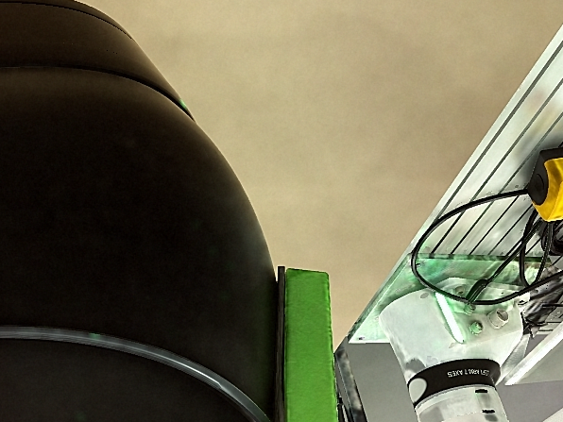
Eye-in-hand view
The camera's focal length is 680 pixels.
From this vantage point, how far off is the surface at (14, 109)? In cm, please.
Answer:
about 9.1 cm
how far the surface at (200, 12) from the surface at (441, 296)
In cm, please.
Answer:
about 65.7 cm
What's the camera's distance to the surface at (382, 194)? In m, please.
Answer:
about 0.551 m
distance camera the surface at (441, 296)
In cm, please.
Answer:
about 93.6 cm
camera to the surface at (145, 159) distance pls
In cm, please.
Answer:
about 9.5 cm
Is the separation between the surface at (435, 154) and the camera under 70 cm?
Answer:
yes
